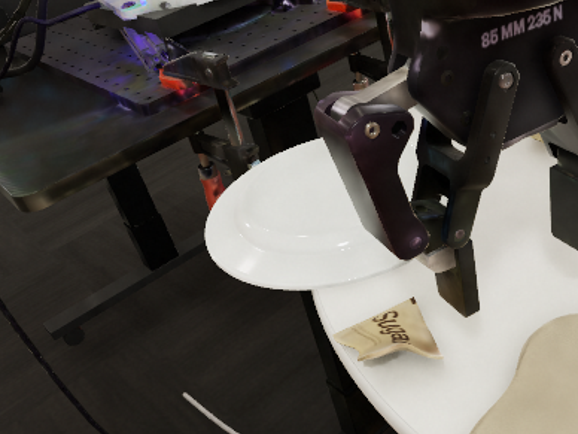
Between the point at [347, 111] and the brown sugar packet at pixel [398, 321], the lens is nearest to the point at [347, 111].
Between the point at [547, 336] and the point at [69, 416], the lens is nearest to the point at [547, 336].
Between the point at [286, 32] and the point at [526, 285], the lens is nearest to the point at [526, 285].
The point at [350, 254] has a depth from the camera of thirty-seven centimetres.
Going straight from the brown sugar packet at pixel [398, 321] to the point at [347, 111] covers fifteen centimetres.
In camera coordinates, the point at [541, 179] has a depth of forty centimetres.
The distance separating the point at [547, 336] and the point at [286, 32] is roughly fifty-two centimetres.
